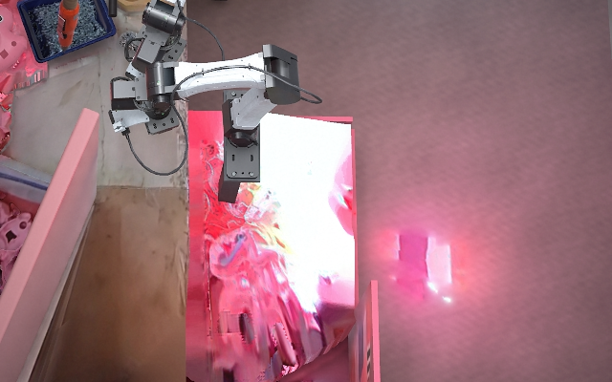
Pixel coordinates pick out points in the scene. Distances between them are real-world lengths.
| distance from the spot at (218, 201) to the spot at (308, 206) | 0.22 m |
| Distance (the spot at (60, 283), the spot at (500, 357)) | 1.30 m |
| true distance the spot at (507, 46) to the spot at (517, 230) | 0.50 m |
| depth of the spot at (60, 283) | 4.50 m |
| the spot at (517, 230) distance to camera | 5.38 m |
